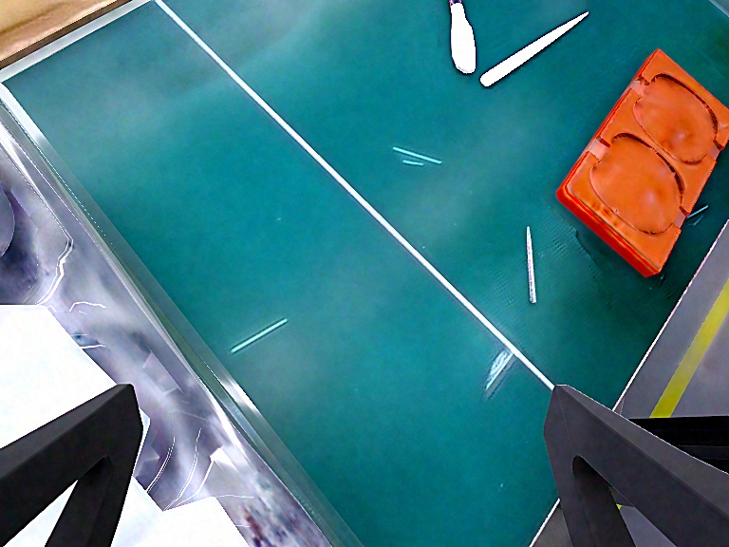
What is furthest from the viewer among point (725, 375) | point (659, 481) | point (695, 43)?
point (725, 375)

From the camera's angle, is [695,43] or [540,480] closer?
[540,480]

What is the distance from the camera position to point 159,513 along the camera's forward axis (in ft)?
0.632

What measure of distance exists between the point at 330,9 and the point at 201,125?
0.462 feet

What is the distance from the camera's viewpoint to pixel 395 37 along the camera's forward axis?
1.298 ft

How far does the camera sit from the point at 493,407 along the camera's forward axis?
0.330 meters

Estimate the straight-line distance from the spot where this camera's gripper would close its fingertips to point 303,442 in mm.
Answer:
195

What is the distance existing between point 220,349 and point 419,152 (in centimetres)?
19.4

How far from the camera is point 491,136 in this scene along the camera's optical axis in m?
0.393

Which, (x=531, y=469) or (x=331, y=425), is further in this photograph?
(x=531, y=469)

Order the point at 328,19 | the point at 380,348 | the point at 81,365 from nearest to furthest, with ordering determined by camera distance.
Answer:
the point at 81,365, the point at 380,348, the point at 328,19

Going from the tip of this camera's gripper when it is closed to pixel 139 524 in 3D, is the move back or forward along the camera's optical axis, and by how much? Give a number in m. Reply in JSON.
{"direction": "forward", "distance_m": 0.077}

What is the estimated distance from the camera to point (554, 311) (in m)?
0.363

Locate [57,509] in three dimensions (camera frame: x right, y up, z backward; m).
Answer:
(-0.111, -0.085, -0.187)

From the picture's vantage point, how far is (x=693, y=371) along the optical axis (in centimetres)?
134.7

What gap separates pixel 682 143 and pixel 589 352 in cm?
20.4

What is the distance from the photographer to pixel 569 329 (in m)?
0.362

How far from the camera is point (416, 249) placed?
1.142 feet

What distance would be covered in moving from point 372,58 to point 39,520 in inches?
13.42

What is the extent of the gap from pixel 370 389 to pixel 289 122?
18.5 centimetres

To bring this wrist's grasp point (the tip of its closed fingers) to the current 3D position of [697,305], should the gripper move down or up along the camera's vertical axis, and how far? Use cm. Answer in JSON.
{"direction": "down", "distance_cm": 5.8}

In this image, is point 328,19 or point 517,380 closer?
point 517,380

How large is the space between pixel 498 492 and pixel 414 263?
0.151 m

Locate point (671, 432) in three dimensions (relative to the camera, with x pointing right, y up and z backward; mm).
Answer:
(399, -206, -671)

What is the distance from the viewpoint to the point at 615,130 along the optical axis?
412 millimetres

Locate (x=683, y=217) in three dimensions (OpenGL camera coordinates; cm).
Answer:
(25.3, 4.4, -40.9)

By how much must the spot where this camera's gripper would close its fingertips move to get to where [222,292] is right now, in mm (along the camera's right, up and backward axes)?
(-80, 18, -192)
